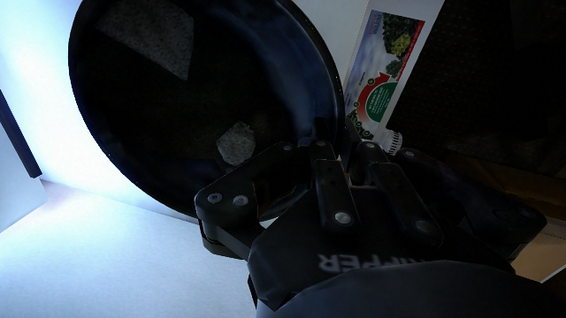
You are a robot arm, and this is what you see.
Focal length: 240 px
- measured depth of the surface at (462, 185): 4.0in
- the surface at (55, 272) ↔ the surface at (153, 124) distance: 10.1in
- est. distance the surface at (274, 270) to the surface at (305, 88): 5.7in
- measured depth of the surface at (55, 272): 11.7in
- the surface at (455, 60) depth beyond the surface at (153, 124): 25.4in
